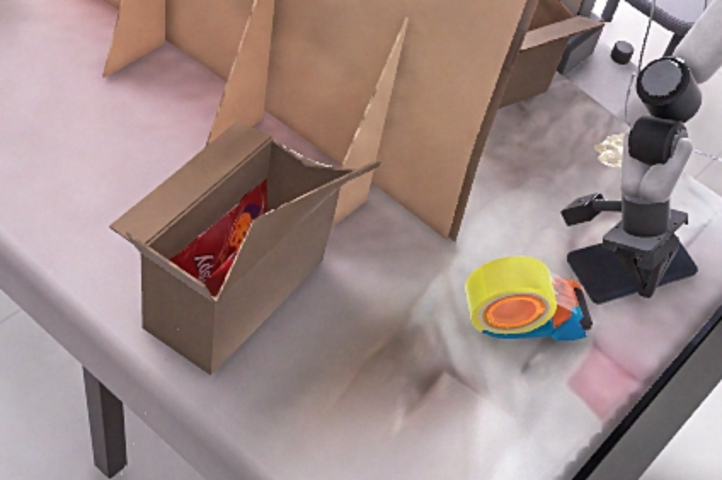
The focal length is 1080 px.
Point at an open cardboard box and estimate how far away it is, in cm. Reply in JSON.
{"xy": [240, 154], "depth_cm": 116.2}
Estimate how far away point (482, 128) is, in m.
1.191
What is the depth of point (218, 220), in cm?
115.5
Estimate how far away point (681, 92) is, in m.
1.211
